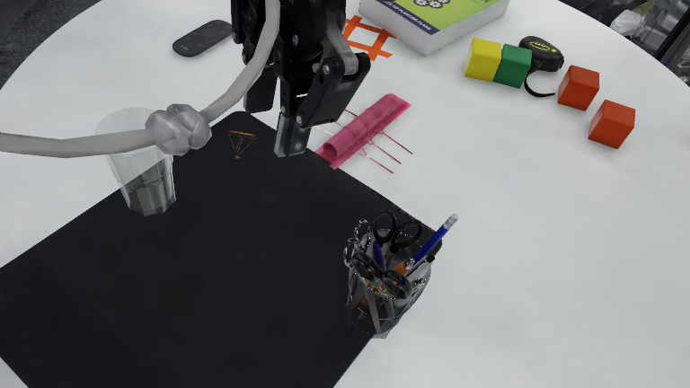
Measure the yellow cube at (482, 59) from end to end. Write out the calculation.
Actual span ≈ 6.9 cm
Edge pixels: (479, 79), (487, 40)
Span in the image = √((487 − 479)² + (79 − 40)²) = 40 px
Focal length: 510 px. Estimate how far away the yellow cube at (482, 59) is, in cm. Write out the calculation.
Depth = focal length × actual span / span in the image = 510 × 6.9 / 40 = 88.0 cm
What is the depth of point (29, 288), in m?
0.556
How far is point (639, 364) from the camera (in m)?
0.581
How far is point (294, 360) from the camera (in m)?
0.537
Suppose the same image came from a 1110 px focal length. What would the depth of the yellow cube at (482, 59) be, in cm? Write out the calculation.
Depth = focal length × actual span / span in the image = 1110 × 6.9 / 40 = 191.5 cm
